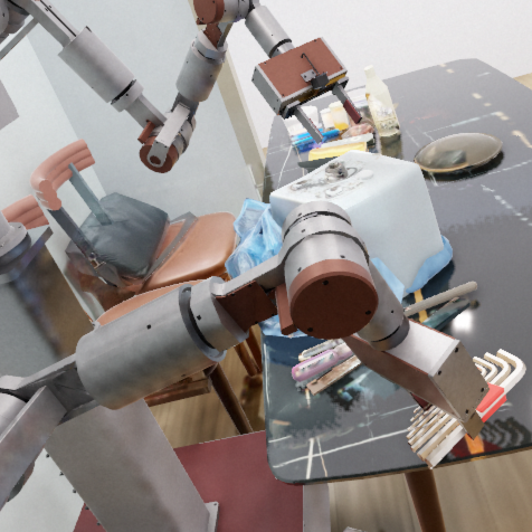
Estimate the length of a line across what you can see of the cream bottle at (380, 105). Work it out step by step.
True size ~ 16.6 cm
Opposite edges: (371, 78), (390, 135)
Apparent size = sqrt((390 - 371)**2 + (135 - 78)**2) = 60 px
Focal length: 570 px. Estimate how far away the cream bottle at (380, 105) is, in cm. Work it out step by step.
Depth = focal length * true size / apparent size = 570 * 16.6 / 60 = 157.7 cm
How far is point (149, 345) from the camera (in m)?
0.458
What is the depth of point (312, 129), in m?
1.005
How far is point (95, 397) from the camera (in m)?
0.474
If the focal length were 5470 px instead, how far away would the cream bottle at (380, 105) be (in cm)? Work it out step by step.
Depth = focal length * true size / apparent size = 5470 * 16.6 / 60 = 1513.4 cm
